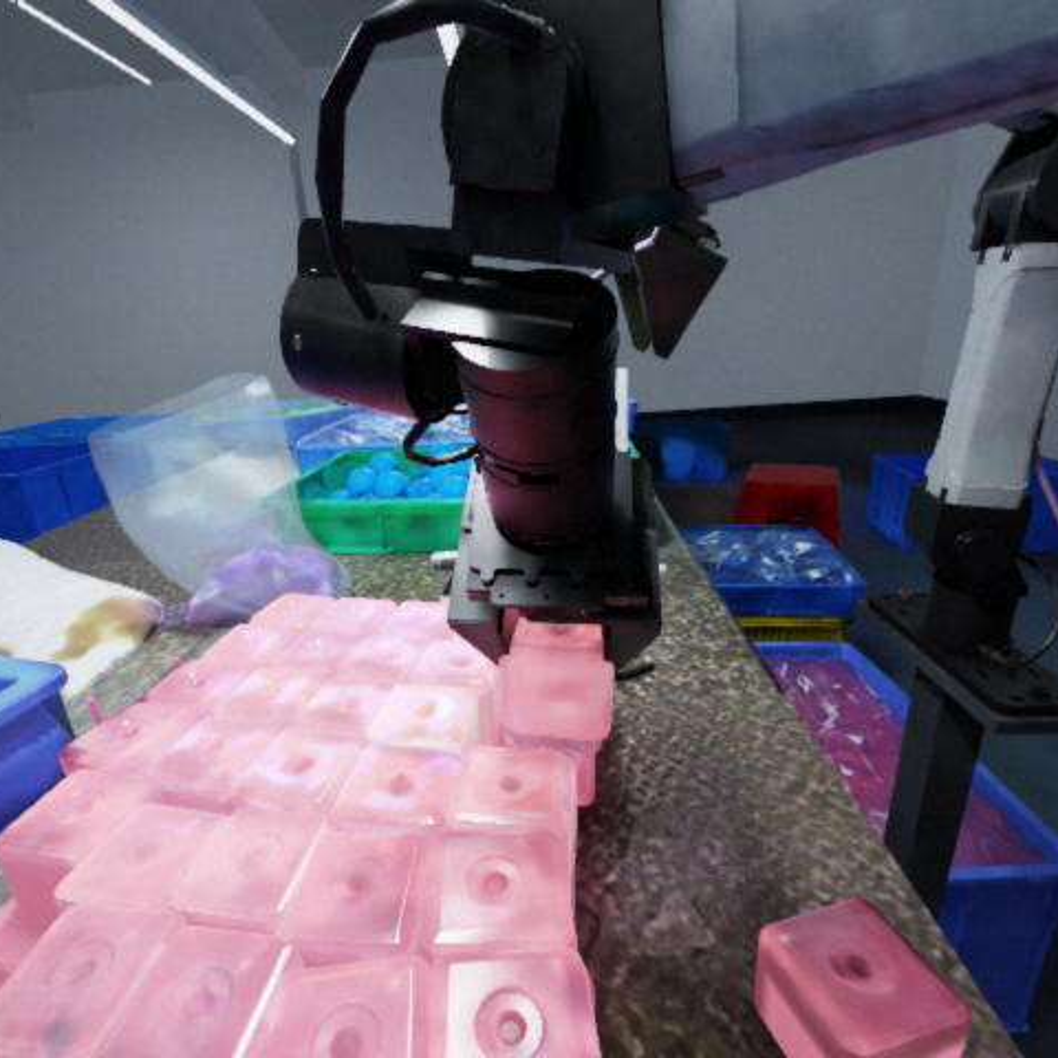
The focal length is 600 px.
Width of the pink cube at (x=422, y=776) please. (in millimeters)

About 55 millimetres

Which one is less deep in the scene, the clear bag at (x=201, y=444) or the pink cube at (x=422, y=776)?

The pink cube

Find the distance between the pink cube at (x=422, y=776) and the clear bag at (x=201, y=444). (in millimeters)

About 498 millimetres

